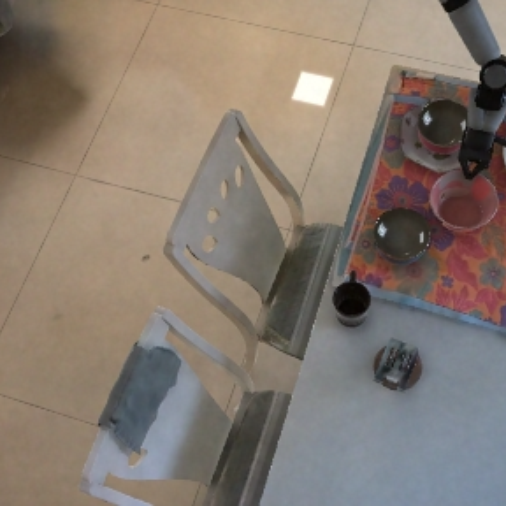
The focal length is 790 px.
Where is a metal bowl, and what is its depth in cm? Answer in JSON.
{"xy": [403, 232], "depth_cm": 173.3}
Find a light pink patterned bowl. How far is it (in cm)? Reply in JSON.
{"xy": [464, 209], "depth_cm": 174.6}
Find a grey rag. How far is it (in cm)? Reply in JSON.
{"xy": [127, 403], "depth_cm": 147.8}
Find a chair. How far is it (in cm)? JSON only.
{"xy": [273, 264], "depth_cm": 200.5}
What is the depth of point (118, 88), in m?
2.897
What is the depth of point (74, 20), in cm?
304.6
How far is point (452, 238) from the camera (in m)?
1.735
